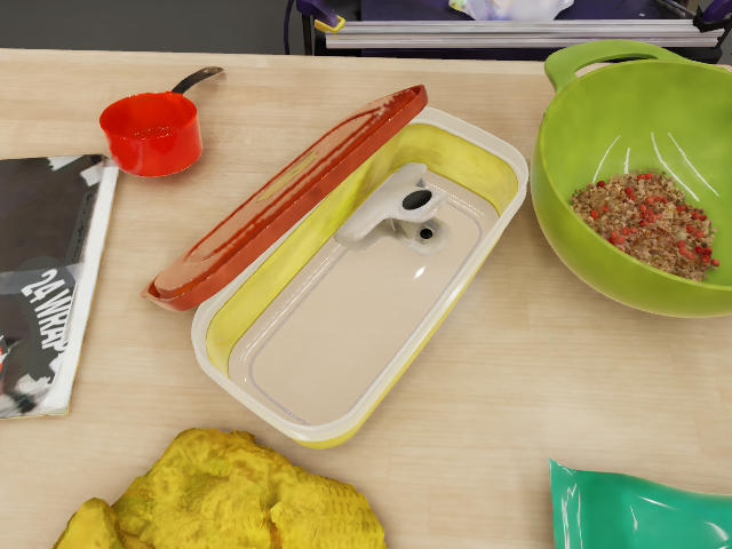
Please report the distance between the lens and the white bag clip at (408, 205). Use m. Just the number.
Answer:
0.373
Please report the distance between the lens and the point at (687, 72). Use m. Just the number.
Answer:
0.385
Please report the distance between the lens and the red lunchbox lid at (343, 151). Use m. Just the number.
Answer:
0.351
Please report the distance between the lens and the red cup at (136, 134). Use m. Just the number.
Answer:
0.466
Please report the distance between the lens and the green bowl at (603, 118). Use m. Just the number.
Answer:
0.414
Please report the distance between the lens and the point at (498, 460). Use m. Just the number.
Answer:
0.332
